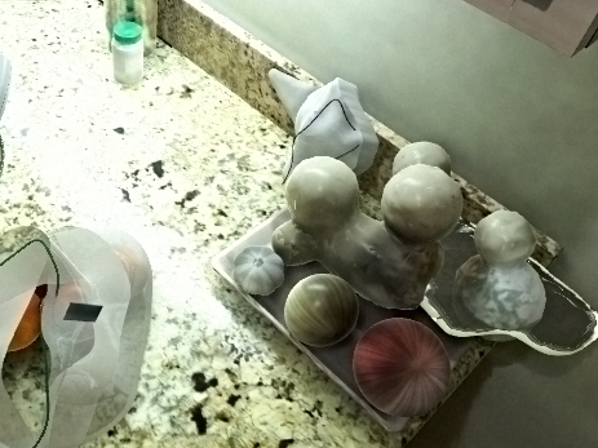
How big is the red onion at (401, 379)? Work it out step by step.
Physical span ~ 9.6 cm
Endpoints: (401, 317), (401, 417)
Apparent span = 417 - 317 = 100 px
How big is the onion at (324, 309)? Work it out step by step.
Physical span ~ 7.9 cm
Endpoints: (284, 309), (358, 309)
Apparent span = 358 - 284 = 74 px
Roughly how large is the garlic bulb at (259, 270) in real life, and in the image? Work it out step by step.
Physical span ~ 5.8 cm
Endpoints: (240, 251), (276, 287)
Apparent span = sqrt((276 - 240)**2 + (287 - 251)**2) = 51 px
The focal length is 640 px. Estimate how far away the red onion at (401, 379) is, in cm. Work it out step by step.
Distance from the camera = focal length * physical span / apparent span = 640 * 9.6 / 100 = 61.4 cm
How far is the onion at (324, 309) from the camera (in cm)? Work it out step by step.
Distance from the camera = focal length * physical span / apparent span = 640 * 7.9 / 74 = 68.3 cm
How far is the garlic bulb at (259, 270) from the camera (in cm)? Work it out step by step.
Distance from the camera = focal length * physical span / apparent span = 640 * 5.8 / 51 = 72.8 cm
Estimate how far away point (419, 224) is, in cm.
68.4
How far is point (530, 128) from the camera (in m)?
0.696
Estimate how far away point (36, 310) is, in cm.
66.6
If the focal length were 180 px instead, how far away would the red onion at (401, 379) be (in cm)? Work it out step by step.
Distance from the camera = focal length * physical span / apparent span = 180 * 9.6 / 100 = 17.3 cm
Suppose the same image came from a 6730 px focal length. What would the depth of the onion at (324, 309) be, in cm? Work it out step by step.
Distance from the camera = focal length * physical span / apparent span = 6730 * 7.9 / 74 = 718.5 cm
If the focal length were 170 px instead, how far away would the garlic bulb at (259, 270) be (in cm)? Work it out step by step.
Distance from the camera = focal length * physical span / apparent span = 170 * 5.8 / 51 = 19.3 cm
